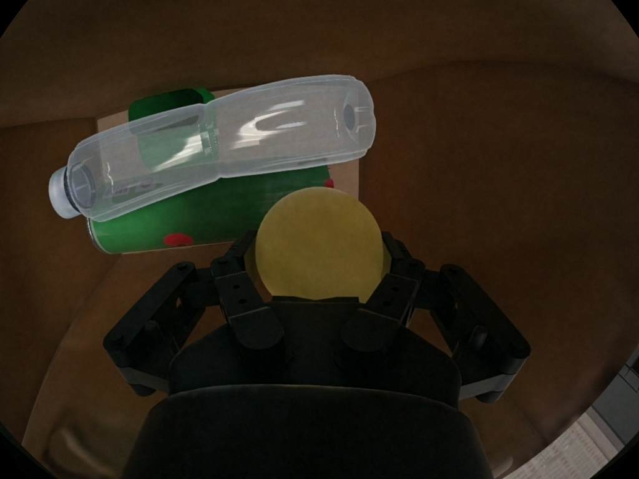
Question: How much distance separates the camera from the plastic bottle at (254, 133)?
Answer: 134 millimetres

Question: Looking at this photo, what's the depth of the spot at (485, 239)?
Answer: 107 millimetres

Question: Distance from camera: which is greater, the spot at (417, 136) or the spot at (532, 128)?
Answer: the spot at (417, 136)

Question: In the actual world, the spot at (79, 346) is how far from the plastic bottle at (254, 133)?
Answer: 197 millimetres

